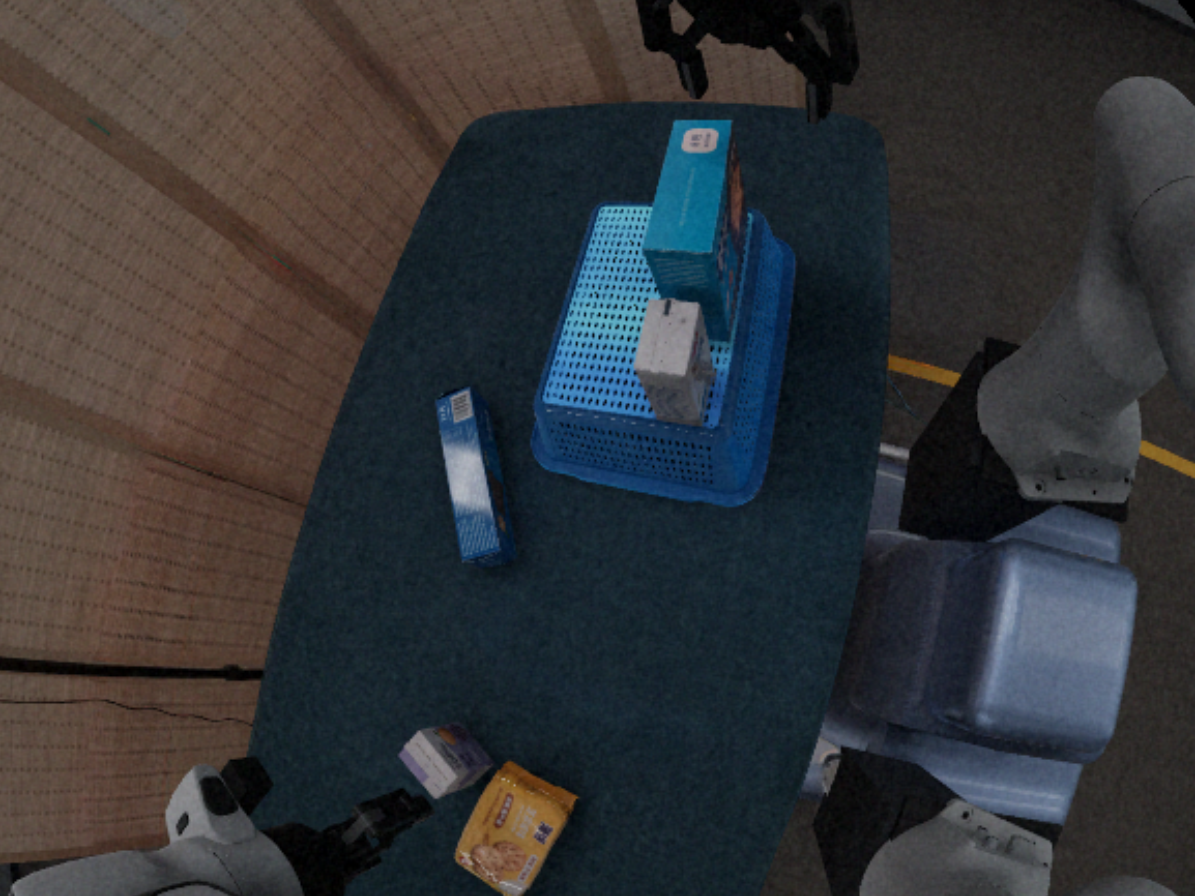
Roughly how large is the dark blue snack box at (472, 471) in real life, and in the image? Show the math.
Real size ≈ 21.4 cm
Endpoints: (457, 389), (491, 566)
Apparent size = √((491 − 457)² + (566 − 389)²) = 180 px
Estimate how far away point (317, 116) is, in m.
0.982
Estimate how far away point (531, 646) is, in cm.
60.9
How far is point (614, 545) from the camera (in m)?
0.600
